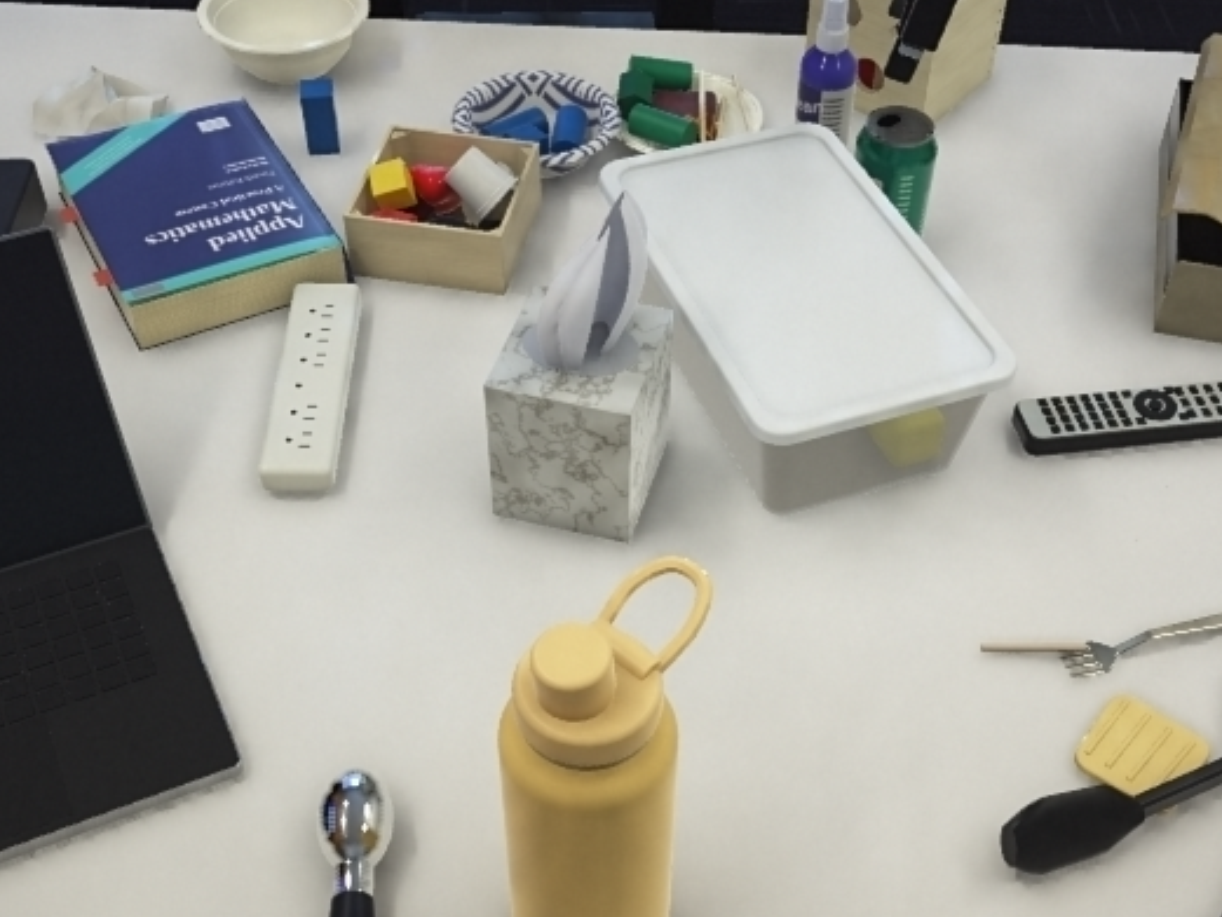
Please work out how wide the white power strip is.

0.053 metres

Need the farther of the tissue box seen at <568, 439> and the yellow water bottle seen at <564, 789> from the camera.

The tissue box

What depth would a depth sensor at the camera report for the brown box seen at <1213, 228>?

1.330 metres

